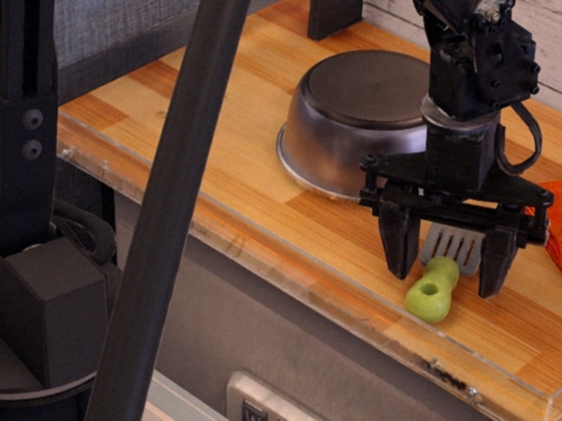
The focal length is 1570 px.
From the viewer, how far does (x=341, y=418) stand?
0.92 metres

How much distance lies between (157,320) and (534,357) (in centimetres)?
50.6

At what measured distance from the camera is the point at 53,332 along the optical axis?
0.63 m

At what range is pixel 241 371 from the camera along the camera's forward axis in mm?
978

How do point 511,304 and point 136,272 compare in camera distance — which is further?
point 511,304

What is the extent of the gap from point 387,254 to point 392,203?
0.04m

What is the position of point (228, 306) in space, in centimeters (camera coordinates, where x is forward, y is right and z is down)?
(95.8, -3.2, 5.9)

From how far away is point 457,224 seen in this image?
0.83m

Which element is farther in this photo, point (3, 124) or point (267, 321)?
point (267, 321)

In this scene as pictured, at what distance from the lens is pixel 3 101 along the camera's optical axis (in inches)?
24.31

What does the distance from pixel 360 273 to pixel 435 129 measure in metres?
0.12

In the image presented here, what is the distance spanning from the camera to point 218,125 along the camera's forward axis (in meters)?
0.99

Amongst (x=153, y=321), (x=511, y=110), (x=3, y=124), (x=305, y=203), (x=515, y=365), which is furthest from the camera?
(x=511, y=110)

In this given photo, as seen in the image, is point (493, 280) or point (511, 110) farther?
point (511, 110)

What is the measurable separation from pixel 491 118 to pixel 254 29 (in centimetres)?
34.7

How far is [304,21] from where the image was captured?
1105mm

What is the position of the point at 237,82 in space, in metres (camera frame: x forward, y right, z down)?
(1.035, -0.029, -0.084)

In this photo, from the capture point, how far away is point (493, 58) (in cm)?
76.0

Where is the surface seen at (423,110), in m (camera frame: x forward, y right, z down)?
(0.784, 0.071, -0.050)

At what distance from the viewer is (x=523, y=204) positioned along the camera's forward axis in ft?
2.62

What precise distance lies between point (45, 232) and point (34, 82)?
73 mm

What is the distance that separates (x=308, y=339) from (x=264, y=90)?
193 millimetres

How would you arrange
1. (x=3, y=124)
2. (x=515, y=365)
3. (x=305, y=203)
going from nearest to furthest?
(x=3, y=124) < (x=515, y=365) < (x=305, y=203)
